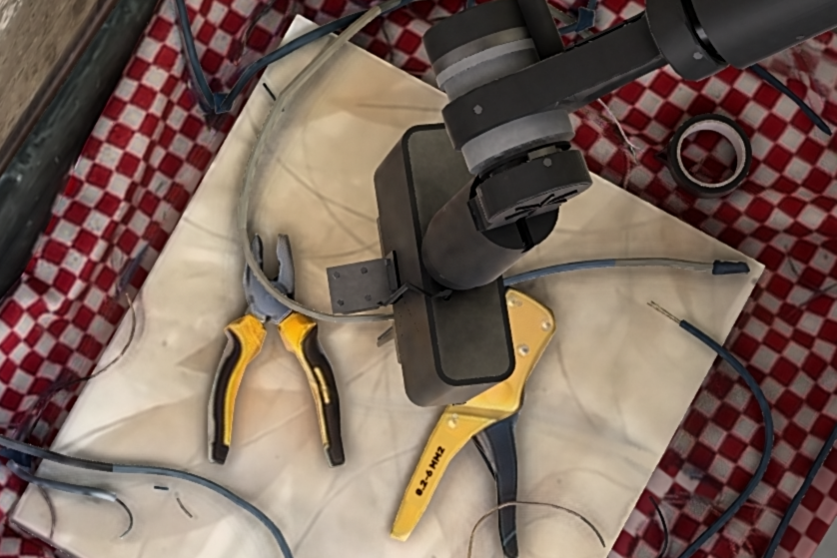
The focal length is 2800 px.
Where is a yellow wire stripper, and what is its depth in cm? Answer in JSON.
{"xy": [493, 414], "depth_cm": 166.8}
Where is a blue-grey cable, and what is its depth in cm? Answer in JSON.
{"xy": [280, 540], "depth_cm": 164.8}
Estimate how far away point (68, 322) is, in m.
1.753
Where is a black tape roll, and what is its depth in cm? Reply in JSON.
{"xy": [744, 164], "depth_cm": 172.1}
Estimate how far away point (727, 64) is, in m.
1.347
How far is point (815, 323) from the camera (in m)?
1.723
